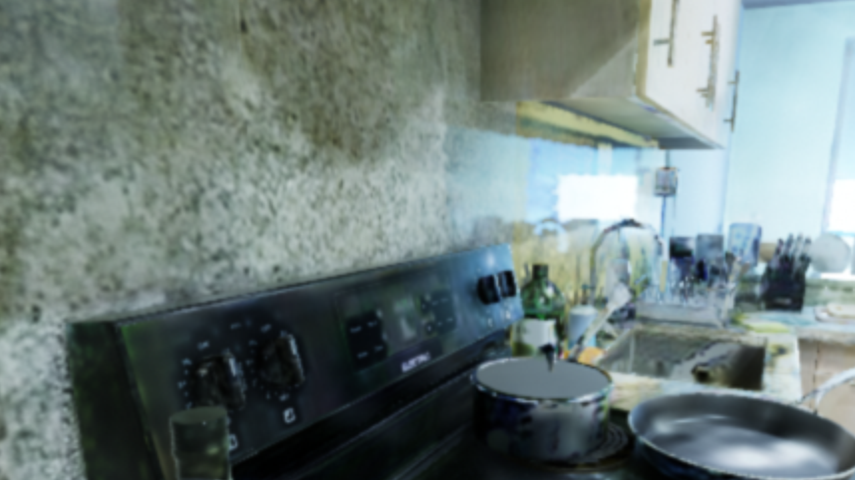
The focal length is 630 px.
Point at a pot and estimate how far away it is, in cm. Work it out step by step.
Pixel: (525, 425)
Opposite edges: (472, 415), (607, 426)
Apparent size = √((607 - 472)² + (426 - 415)²) = 135 px
Actual size ≈ 19.9 cm
Distance = focal length · actual size / apparent size = 630 · 19.9 / 135 = 92.9 cm
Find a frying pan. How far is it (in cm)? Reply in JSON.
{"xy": [744, 441], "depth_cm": 97.3}
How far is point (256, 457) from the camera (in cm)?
62.7
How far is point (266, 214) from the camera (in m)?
0.693
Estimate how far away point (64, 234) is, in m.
0.500
